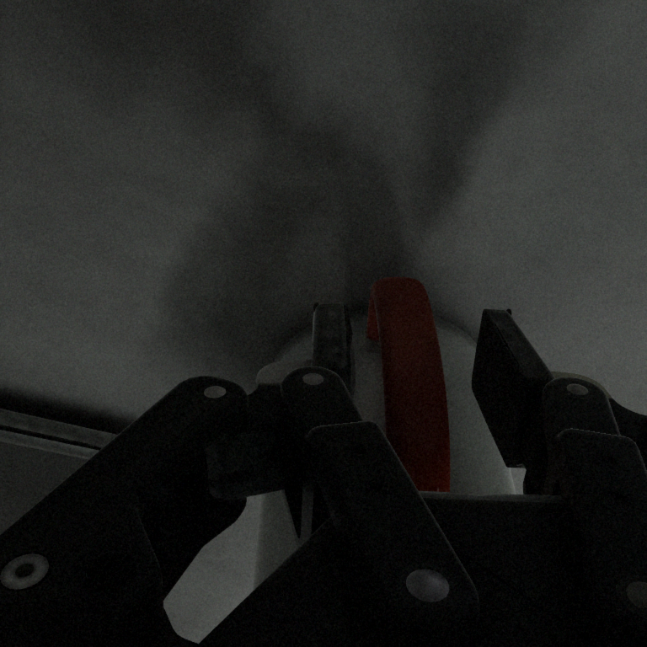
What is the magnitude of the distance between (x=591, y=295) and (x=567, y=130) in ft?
0.212

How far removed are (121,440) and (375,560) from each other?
4.8 centimetres

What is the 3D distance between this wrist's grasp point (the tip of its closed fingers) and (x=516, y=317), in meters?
0.065

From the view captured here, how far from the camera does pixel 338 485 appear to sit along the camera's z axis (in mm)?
90

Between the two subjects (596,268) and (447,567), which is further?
(596,268)

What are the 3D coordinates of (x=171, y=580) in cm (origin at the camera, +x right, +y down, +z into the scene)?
(-2.5, 4.3, 10.9)

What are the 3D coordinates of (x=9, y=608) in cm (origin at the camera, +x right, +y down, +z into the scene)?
(-3.6, 3.2, 7.4)

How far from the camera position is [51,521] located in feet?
0.285

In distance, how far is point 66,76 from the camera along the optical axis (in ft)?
0.526

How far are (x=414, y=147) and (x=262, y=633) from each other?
0.436 feet

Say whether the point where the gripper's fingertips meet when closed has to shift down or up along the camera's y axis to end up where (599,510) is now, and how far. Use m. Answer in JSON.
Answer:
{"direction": "down", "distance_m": 0.020}

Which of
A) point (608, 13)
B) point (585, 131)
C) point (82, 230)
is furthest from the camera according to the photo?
point (82, 230)

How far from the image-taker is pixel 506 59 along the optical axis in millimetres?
157

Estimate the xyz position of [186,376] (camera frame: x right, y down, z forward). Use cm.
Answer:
(-5.1, 2.0, 24.5)

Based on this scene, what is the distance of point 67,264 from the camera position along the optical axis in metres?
0.205

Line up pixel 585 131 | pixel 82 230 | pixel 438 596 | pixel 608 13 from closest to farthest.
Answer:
pixel 438 596
pixel 608 13
pixel 585 131
pixel 82 230

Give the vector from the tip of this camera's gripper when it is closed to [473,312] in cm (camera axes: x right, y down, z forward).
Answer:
(2.8, -0.9, 4.7)

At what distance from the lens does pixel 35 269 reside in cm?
20.6

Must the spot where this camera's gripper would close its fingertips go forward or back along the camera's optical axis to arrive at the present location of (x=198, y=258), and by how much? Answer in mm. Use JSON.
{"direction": "forward", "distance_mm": 30}

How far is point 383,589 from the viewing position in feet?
0.241

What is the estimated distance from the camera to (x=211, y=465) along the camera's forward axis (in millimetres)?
118

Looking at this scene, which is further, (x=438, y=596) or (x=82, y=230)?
(x=82, y=230)

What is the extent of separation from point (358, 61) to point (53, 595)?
131 millimetres

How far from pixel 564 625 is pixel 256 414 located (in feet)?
0.210

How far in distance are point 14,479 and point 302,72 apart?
0.197m

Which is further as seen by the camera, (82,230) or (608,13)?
(82,230)

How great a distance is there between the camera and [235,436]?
118 millimetres
